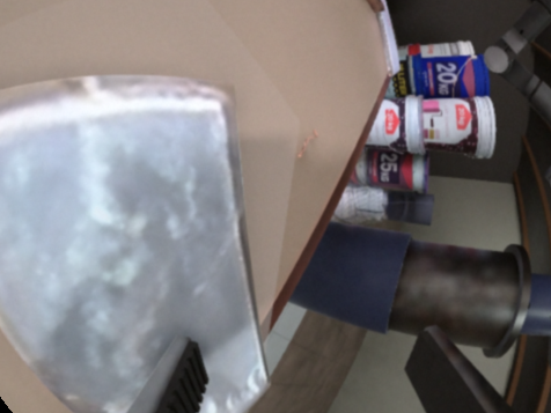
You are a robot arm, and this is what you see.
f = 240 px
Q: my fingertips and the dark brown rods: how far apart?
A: 334 millimetres
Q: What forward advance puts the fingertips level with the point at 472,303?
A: 131 millimetres
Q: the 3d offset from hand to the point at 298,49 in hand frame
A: 1 millimetre left, 122 millimetres up, 61 millimetres forward
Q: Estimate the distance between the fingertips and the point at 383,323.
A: 289 millimetres
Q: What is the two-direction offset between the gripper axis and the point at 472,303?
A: 238 millimetres right, 113 millimetres down
